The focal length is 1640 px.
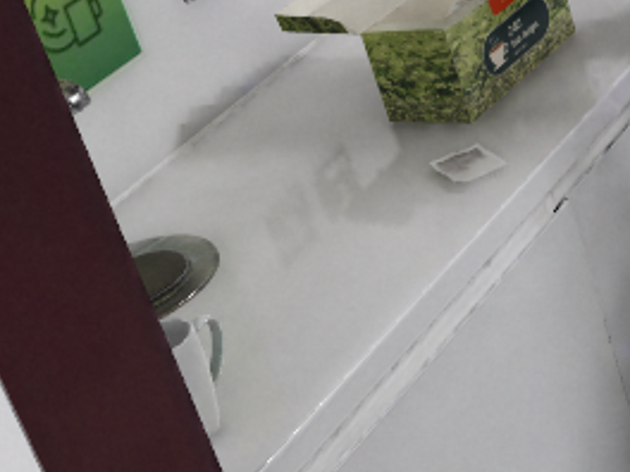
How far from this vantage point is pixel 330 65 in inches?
89.58

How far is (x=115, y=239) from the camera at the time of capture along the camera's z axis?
4.188 feet

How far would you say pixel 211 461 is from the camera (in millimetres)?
1367

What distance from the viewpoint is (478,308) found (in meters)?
1.685

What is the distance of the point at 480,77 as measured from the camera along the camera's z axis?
1.938 m

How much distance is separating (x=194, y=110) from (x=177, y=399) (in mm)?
906

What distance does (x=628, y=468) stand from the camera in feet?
6.379

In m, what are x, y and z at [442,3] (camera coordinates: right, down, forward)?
(0.164, -0.299, 2.088)

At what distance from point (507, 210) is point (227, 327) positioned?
31.9cm

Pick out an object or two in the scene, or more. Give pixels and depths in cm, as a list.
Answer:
- tea bag (483, 158): 182.7 cm

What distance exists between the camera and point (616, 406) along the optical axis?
191.9cm

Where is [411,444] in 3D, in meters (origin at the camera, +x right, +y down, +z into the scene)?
(0.094, 0.202, 1.599)

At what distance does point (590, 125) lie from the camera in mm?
1862

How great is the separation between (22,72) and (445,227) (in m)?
0.636
